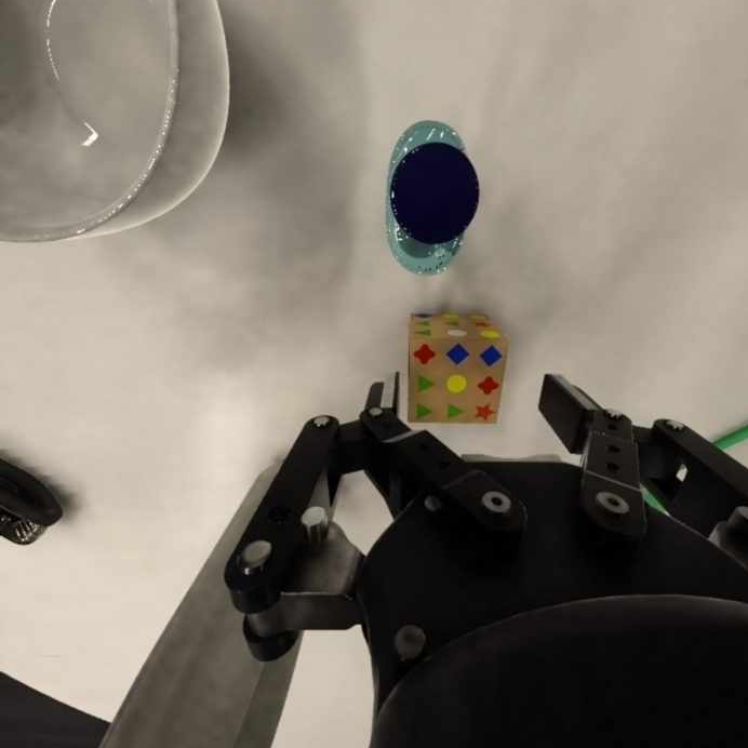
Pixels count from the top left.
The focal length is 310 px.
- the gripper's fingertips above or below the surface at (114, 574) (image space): above
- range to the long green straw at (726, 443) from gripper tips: 24.7 centimetres
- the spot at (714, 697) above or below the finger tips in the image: below
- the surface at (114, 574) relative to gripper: left: 33.4 centimetres, then down: 24.5 centimetres, then forward: 6.0 centimetres
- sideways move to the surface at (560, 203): right: 6.1 centimetres
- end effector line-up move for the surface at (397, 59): left: 3.6 centimetres, then up: 15.6 centimetres
